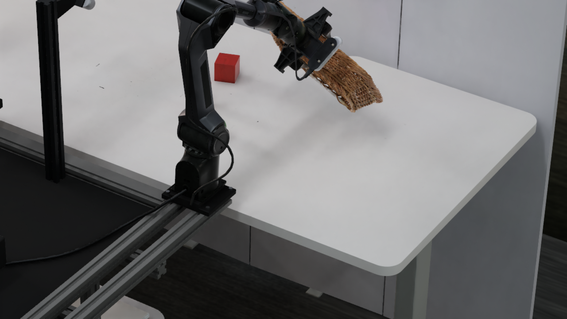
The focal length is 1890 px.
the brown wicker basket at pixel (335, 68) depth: 4.06 m.
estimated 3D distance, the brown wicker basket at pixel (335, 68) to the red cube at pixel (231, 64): 0.39 m.
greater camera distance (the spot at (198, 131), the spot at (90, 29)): The spot at (90, 29).
